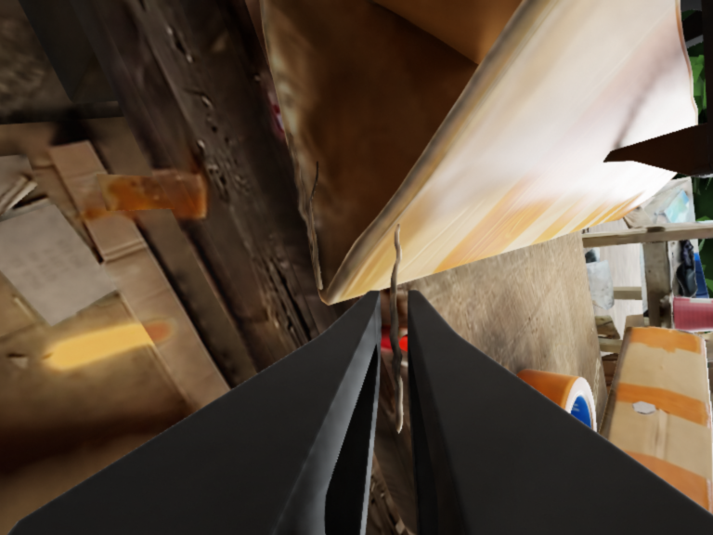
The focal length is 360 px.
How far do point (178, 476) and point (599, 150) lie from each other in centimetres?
20.9

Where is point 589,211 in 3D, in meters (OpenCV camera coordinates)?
(0.212, -0.051, 0.301)

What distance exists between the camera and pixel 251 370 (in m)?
0.42

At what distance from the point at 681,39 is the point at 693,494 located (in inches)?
18.93

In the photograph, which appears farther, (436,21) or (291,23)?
(436,21)

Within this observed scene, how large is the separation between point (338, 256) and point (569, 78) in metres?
0.10

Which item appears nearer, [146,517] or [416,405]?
[146,517]

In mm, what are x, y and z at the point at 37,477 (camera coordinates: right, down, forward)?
(-237, 160, 310)

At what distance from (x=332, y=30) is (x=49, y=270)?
0.980 ft

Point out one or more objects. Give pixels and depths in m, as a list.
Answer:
- thin brown strip [395,349]: 0.091 m
- small card [38,254]: 0.316 m
- orange tape scrap [147,194]: 0.234 m

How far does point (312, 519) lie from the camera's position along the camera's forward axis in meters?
0.04

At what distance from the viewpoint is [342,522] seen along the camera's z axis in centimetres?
6.9

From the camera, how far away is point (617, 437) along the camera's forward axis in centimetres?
43.1

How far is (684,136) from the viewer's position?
129 millimetres

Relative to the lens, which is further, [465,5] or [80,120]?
[80,120]

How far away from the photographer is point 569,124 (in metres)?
0.12

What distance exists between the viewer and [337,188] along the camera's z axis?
0.482 feet

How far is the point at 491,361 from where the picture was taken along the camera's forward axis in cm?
4.9
